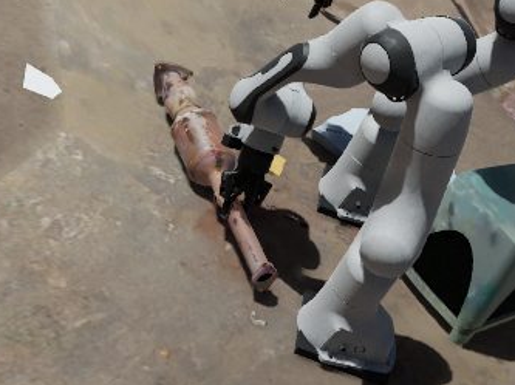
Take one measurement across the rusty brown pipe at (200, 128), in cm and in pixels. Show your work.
Physical size ≈ 11.0 cm
Opposite edges: (175, 141), (216, 120)
Size in the image = √((216 - 175)² + (141 - 120)²) = 46 px
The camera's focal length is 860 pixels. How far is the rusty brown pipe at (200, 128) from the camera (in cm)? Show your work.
Depth = focal length · physical size / size in the image = 860 · 11.0 / 46 = 205.7 cm
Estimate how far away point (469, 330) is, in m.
1.908
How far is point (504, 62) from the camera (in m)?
1.746
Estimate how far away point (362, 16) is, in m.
1.479
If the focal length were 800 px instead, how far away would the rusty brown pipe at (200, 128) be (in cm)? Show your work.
Depth = focal length · physical size / size in the image = 800 · 11.0 / 46 = 191.3 cm
